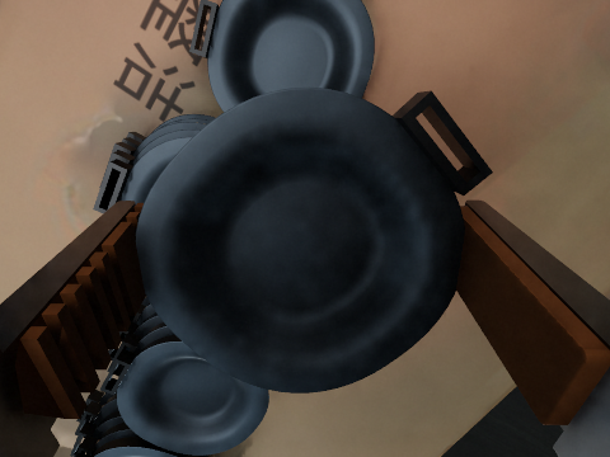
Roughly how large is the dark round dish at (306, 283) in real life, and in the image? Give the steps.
Physical span ≈ 6.7 cm
Opposite edges: (176, 335), (457, 124)
Span in the image = √((457 − 176)² + (335 − 124)²) = 351 px
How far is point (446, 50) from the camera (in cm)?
13.7
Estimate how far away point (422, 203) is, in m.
0.064
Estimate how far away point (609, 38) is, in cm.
13.6
